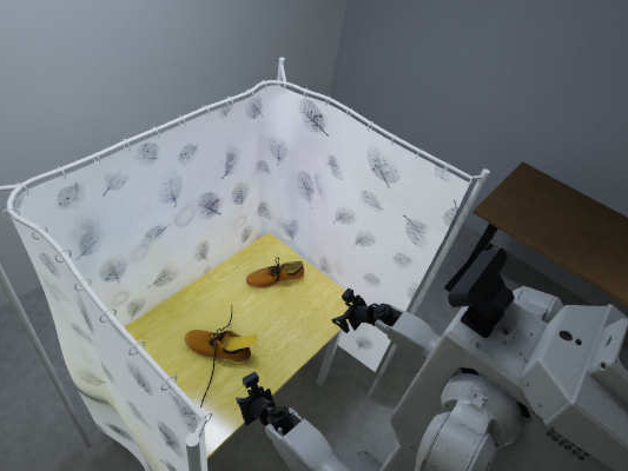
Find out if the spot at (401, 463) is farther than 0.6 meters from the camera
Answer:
Yes.
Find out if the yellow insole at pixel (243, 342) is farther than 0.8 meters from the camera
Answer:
Yes.
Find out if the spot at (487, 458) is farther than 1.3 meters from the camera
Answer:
No.
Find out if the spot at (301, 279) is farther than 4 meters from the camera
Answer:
No.
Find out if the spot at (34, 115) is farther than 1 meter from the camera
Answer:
Yes.
